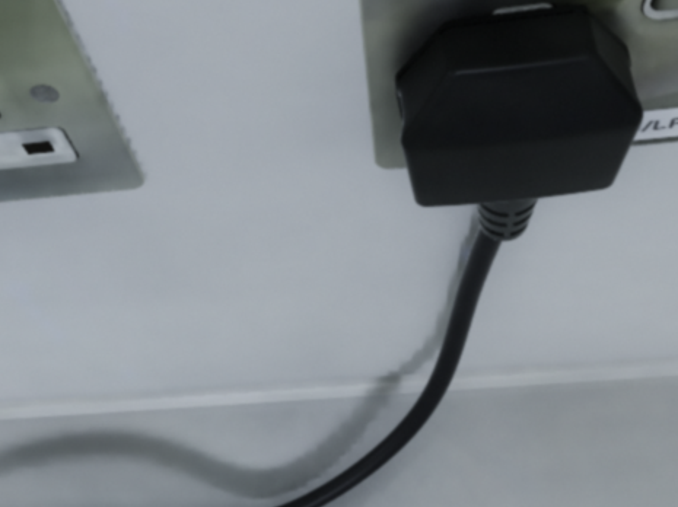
Does the black plug fit in 10 centimetres of space side to side? Return a boolean.
=> True
